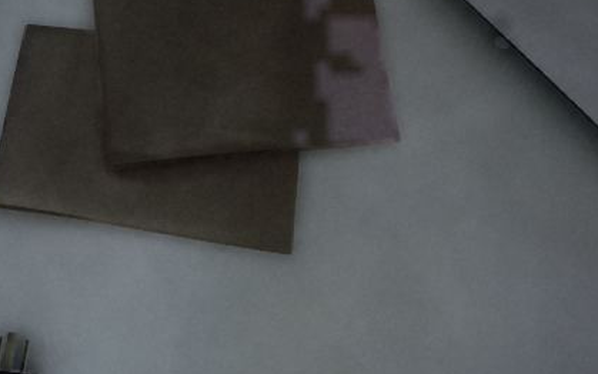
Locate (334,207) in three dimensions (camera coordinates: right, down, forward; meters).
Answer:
(0.020, 0.012, 0.404)

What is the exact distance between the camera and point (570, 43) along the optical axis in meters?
0.386

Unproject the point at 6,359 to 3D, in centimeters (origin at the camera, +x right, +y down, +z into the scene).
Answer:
(-14.4, 8.5, 34.1)

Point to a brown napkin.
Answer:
[187,96]

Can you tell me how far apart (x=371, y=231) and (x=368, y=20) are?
0.412 feet

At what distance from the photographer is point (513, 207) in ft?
1.393

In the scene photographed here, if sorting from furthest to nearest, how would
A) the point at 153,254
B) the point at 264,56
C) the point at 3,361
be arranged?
the point at 264,56, the point at 153,254, the point at 3,361

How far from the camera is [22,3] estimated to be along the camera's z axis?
38.9cm

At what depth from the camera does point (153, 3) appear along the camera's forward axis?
1.312 feet

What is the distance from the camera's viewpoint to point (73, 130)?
1.246 ft

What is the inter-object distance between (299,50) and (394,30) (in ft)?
0.202

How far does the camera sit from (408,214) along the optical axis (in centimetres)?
41.1

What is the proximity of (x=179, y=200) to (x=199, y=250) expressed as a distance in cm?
2.9

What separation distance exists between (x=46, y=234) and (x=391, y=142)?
0.658 ft

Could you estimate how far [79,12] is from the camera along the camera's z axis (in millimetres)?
394

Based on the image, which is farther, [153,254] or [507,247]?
[507,247]

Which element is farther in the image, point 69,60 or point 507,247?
point 507,247

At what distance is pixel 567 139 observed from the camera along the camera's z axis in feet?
1.439
